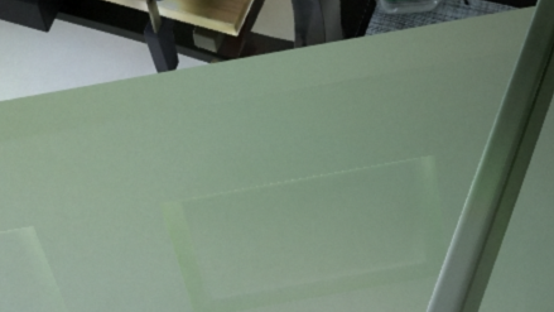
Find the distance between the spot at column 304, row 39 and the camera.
4.05 metres
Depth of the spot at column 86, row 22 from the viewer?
4.27 metres
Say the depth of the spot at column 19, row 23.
4.27 metres
